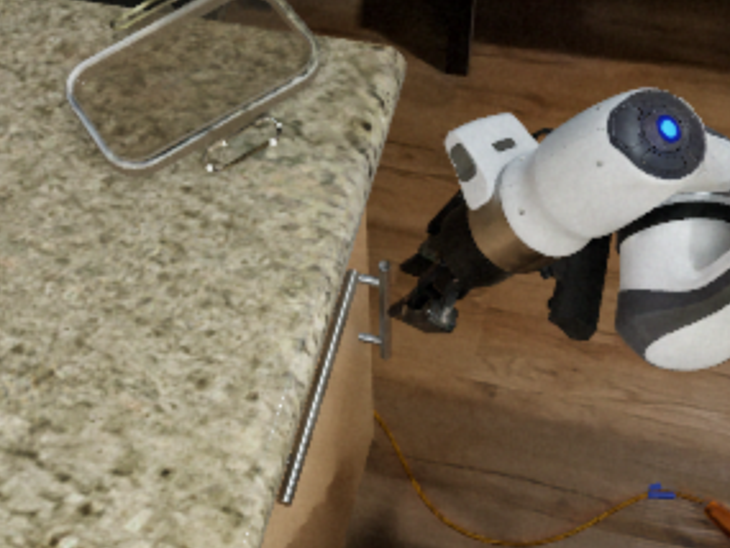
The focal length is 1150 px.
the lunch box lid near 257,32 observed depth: 3.0 ft.
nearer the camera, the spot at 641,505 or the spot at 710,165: The spot at 710,165.
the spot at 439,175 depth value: 6.2 ft.
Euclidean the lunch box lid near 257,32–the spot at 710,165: 1.2 ft.
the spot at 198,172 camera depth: 2.9 ft.
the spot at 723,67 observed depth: 6.5 ft.
